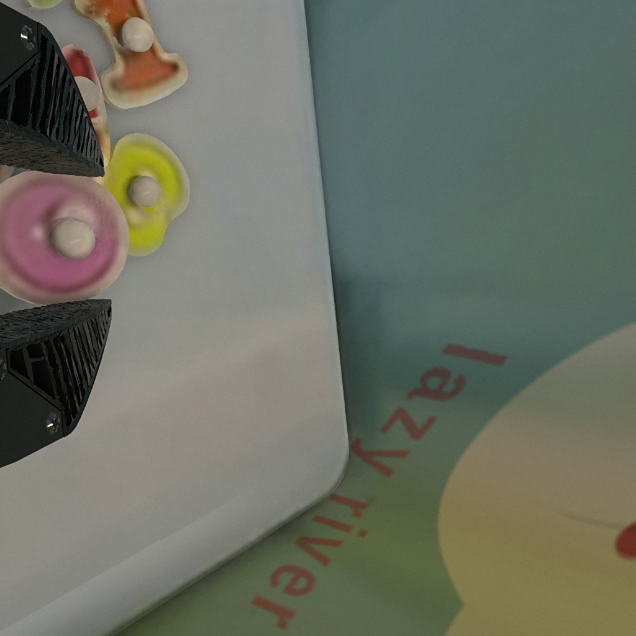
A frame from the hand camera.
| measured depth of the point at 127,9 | 24 centimeters |
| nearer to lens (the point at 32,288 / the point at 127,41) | the point at 32,288 |
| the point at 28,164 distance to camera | 17 centimeters |
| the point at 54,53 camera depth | 15 centimeters |
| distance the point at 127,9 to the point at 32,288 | 12 centimeters |
